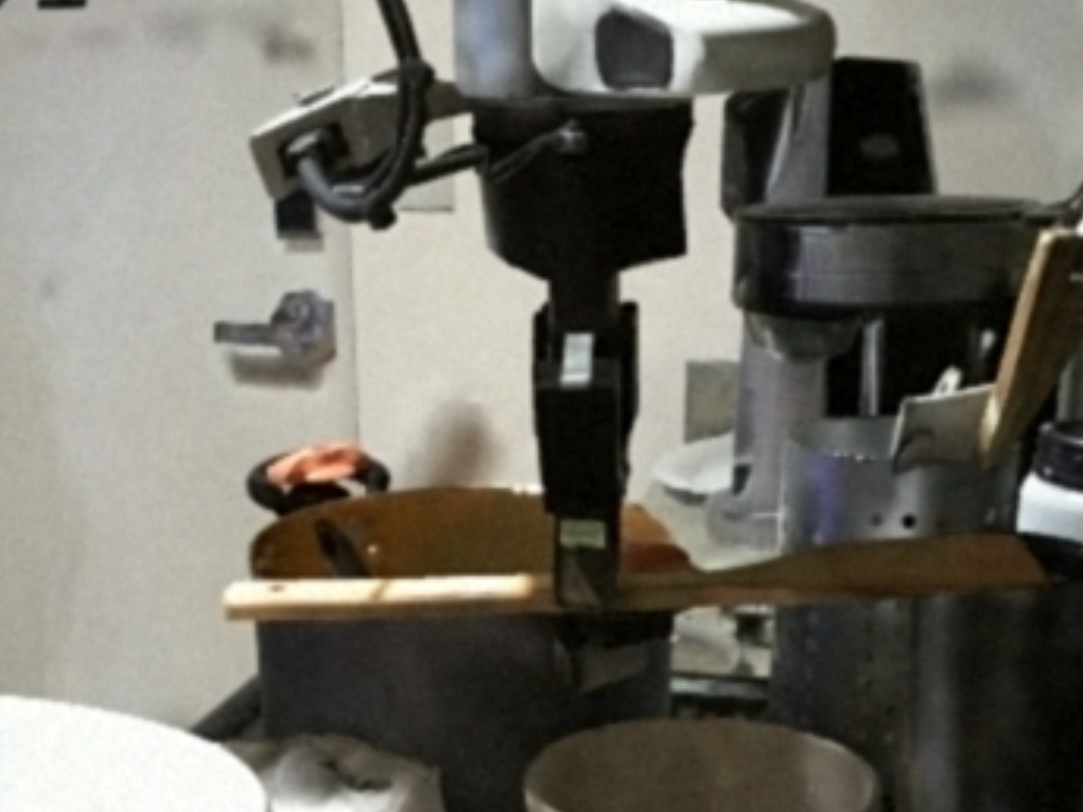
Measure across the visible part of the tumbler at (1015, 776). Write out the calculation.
Real size ≈ 7.3 cm
Opposite edges: (897, 765), (1082, 783)
Apparent size = √((1082 - 897)² + (783 - 765)²) = 186 px
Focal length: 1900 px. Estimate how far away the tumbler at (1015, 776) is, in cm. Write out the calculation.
Distance from the camera = focal length · real size / apparent size = 1900 · 7.3 / 186 = 74.6 cm
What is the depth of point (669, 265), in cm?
199.9
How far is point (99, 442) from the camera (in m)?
2.456
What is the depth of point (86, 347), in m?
2.420
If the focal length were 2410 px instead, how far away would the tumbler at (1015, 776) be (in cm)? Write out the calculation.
Distance from the camera = focal length · real size / apparent size = 2410 · 7.3 / 186 = 94.6 cm
